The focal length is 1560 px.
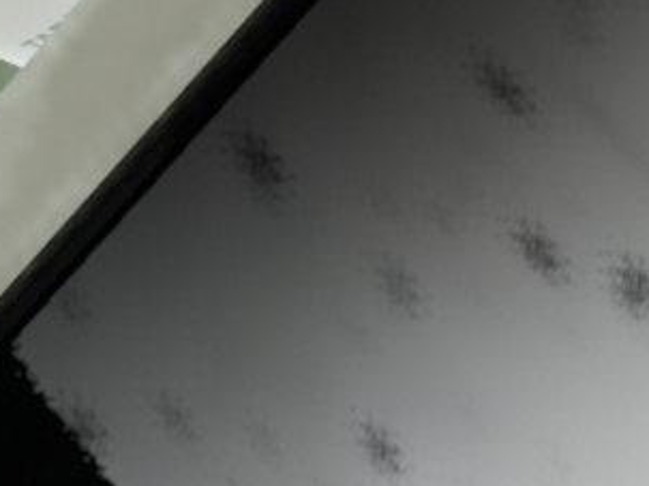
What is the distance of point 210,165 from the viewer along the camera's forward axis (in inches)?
1.39

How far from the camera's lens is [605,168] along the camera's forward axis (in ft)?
0.156

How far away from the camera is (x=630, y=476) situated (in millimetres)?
73

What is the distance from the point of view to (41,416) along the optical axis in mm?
39

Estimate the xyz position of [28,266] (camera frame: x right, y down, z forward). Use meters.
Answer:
(-0.007, 0.001, 0.036)

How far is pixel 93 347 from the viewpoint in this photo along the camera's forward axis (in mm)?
38

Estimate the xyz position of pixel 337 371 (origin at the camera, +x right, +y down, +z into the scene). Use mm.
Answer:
(0, 4, 47)

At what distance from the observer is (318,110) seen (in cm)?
3.6

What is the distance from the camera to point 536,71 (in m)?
0.041

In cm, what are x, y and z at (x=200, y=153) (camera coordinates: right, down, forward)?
(-0.3, -0.2, 3.5)

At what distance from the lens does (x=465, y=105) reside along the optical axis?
4.0 cm

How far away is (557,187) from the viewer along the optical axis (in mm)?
46

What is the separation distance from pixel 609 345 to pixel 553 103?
1.8 centimetres
